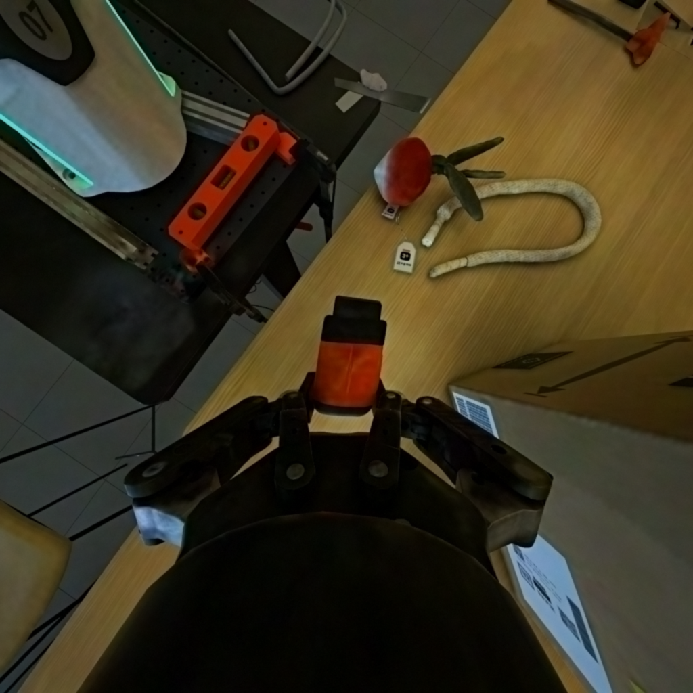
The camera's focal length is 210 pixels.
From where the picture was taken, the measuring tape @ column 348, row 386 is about 122 mm away.
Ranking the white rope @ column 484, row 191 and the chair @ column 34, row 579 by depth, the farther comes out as the chair.
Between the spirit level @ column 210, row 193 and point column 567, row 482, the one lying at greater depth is the spirit level @ column 210, row 193.
